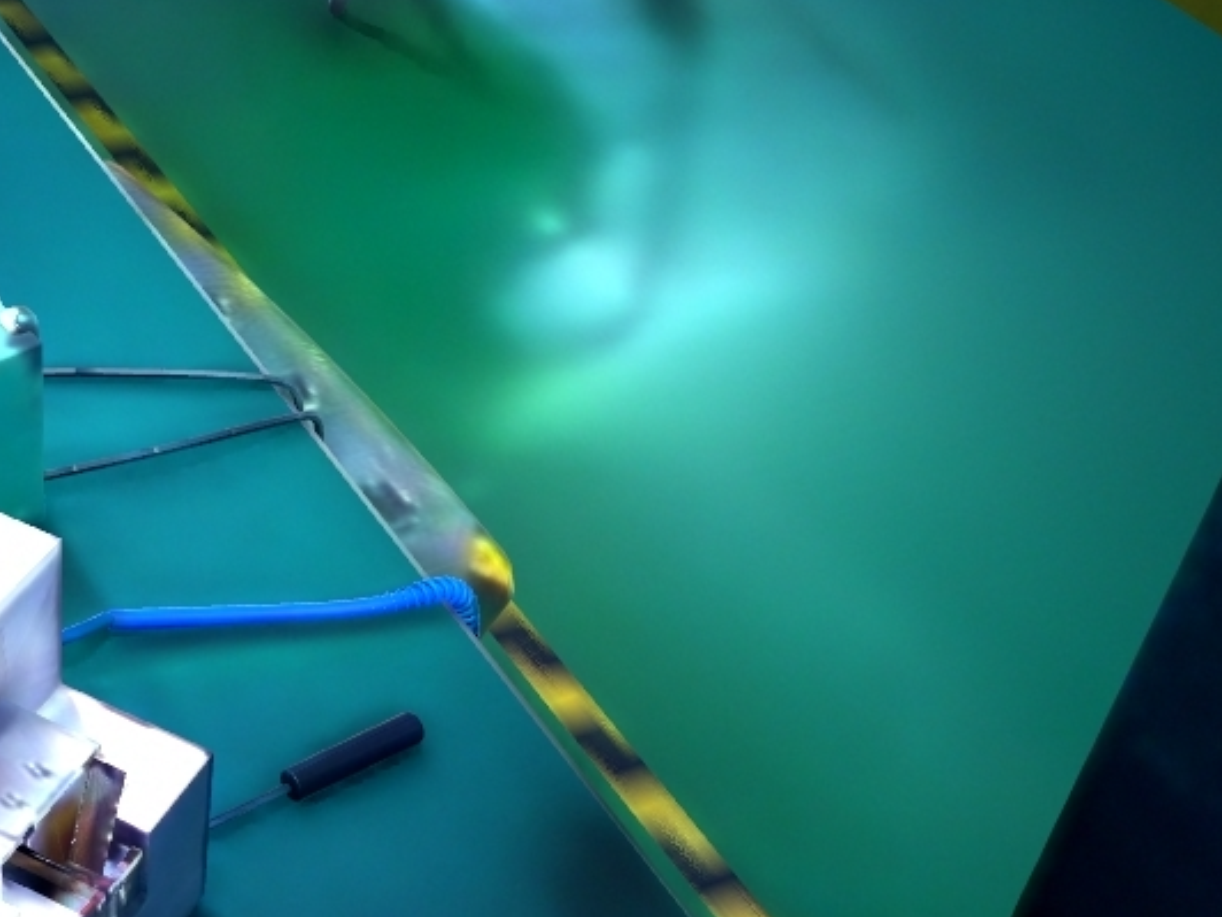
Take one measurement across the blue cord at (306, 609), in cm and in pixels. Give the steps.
Real span ~ 15.8 cm
Opposite edges: (99, 614), (477, 606)
Span in pixels = sqrt((477 - 99)**2 + (614 - 606)**2) = 378 px
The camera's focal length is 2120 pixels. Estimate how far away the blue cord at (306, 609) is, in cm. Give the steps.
Depth = focal length * real span / span in pixels = 2120 * 15.8 / 378 = 88.6 cm
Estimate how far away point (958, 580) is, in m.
2.12
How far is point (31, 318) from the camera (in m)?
0.83
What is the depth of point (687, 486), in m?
2.19
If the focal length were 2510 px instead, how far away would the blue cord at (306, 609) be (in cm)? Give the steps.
Depth = focal length * real span / span in pixels = 2510 * 15.8 / 378 = 104.9 cm
